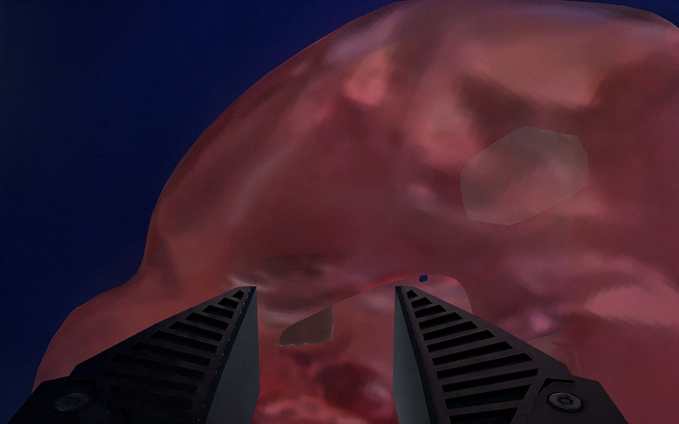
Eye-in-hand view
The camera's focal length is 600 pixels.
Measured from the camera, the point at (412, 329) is 12 cm away.
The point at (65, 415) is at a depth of 9 cm.
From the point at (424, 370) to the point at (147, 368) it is 5 cm.
